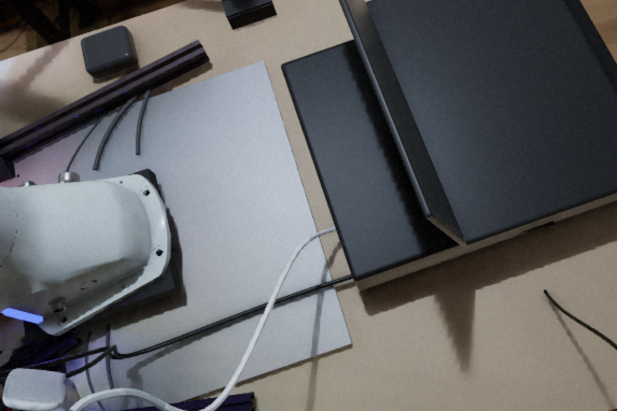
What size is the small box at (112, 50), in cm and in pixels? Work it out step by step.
Physical span: about 7.4 cm
Edges: (84, 60), (134, 43)
Span in pixels = sqrt((134 - 84)^2 + (60 - 43)^2) = 53 px
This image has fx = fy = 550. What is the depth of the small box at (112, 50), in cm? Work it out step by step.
Distance from the camera = focal length * physical span / span in pixels = 550 * 7.4 / 53 = 76.8 cm
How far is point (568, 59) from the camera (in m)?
0.641
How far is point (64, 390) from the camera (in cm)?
34.1
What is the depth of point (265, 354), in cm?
66.1
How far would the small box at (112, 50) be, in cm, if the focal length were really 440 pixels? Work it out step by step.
Distance from the camera = focal length * physical span / span in pixels = 440 * 7.4 / 53 = 61.4 cm
